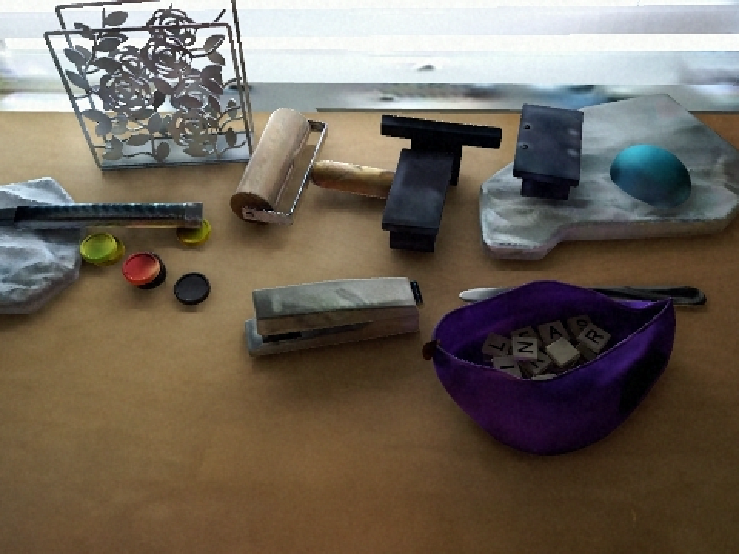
The distance from the camera to the irregular grey-white slab near (696,143) exceeds that to the stapler near (367,300) by 138 mm.
From the viewpoint of this photo, the metal rose napkin holder near (156,153) is 688 mm away.
The 3D distance between the purple bag near (607,402) and the metal rose napkin holder near (156,153) comes to 458 mm.
In this image, the depth of the wooden roller near (264,166) is roughly 646 mm.
From the irregular grey-white slab near (696,143) to the wooden roller near (264,166) it is 403 mm.
